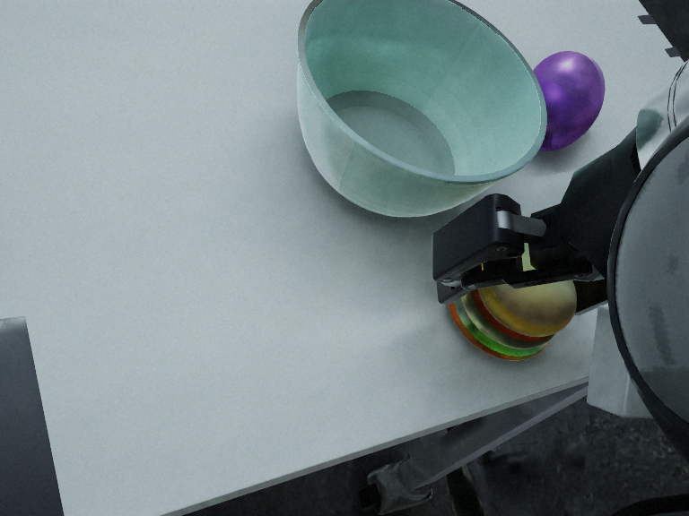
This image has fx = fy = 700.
Is the spot at pixel [201, 159] located more distant from the camera compared to the green bowl at pixel [386, 105]?
1) No
2) Yes
Answer: 1
The spot at pixel [199, 331] is how far from the camera?
1) 59 cm
2) 38 cm
3) 25 cm
Answer: 2
camera distance: the spot at pixel [300, 224] less than the spot at pixel [82, 446]?
1) Yes
2) No
Answer: 2
Find which of the spot at pixel [65, 33] and the spot at pixel [163, 253] lies farther from the camera.
1) the spot at pixel [163, 253]
2) the spot at pixel [65, 33]
Answer: 2
